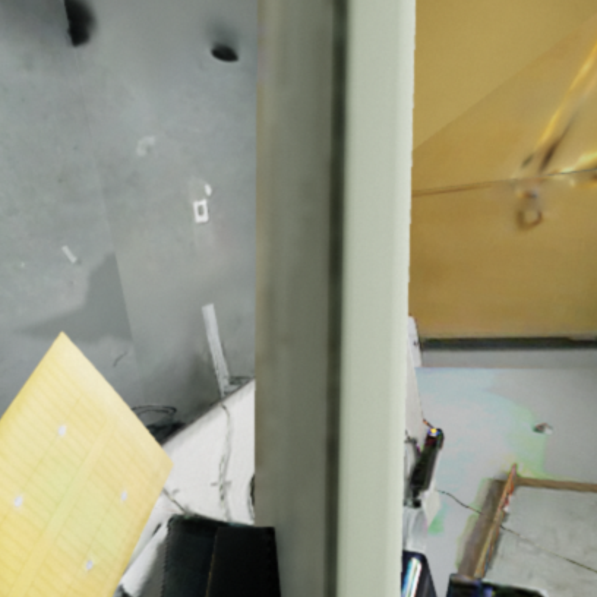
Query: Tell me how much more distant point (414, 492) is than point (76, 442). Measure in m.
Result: 1.278 m
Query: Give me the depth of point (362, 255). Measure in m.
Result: 0.025 m
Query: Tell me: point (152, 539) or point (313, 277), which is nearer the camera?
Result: Point (313, 277)
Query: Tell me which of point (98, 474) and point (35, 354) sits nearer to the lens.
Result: Point (98, 474)
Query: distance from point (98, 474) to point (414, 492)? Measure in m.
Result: 1.404 m
